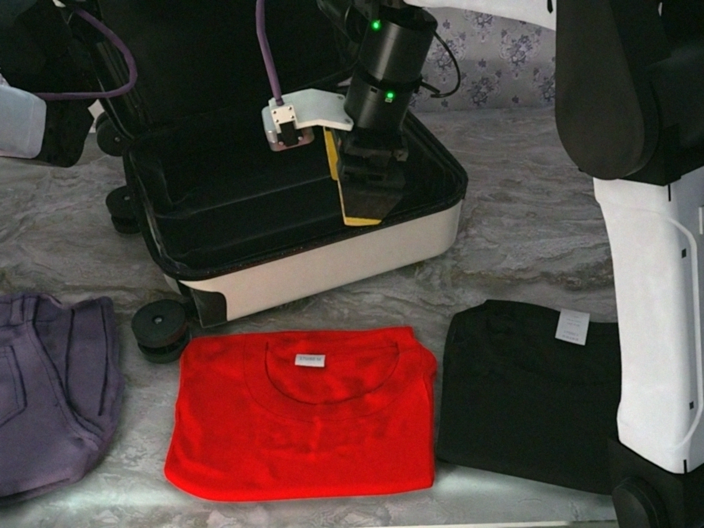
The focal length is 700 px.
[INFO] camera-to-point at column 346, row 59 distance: 39.1 inches
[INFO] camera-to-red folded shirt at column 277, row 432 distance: 25.9 inches
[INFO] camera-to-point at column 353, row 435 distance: 25.6 inches
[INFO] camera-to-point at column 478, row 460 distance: 24.5 inches
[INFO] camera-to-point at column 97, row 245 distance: 36.3 inches
